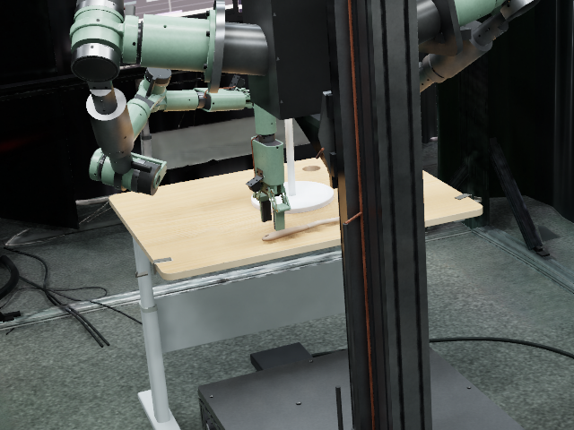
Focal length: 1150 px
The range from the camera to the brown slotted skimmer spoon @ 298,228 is 266 cm.
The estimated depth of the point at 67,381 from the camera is 337 cm.
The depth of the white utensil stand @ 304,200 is 285 cm.
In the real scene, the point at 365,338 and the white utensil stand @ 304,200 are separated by 81 cm, point to point.
